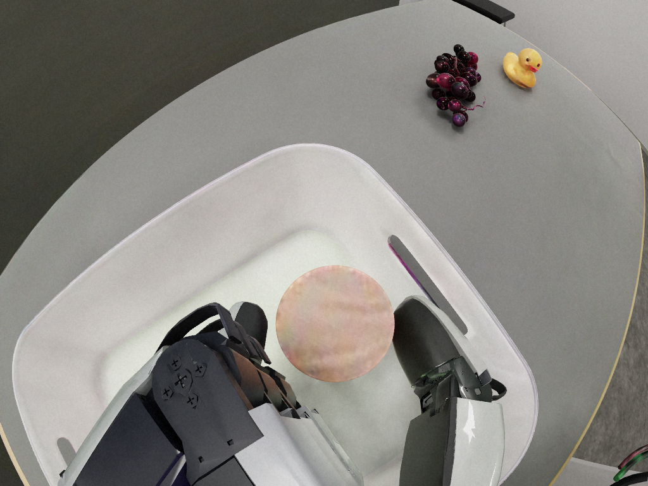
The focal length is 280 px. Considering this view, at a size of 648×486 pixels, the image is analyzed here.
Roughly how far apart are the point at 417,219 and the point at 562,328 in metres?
0.216

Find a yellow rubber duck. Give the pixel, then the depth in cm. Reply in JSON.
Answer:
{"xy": [516, 73], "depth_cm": 31.1}

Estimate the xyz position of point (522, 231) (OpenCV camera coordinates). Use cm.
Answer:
(19.8, -1.2, 23.1)

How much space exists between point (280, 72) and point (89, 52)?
0.313 metres

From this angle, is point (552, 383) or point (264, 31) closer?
point (552, 383)

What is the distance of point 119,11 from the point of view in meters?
0.236

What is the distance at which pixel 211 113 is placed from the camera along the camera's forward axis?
28.9 cm

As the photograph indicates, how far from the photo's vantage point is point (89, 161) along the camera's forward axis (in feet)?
1.225

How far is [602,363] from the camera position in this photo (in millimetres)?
173

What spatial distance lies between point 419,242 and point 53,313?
23.2 cm

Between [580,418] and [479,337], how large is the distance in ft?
0.708

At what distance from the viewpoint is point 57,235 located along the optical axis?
0.757 ft

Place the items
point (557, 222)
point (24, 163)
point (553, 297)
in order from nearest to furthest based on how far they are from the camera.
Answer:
1. point (553, 297)
2. point (557, 222)
3. point (24, 163)

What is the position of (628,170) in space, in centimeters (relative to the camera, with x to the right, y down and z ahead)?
(56.0, -13.3, 28.0)

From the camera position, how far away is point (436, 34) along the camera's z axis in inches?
15.02

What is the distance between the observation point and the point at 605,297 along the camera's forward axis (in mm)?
200

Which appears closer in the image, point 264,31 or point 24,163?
point 24,163

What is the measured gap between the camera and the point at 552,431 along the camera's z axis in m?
0.154
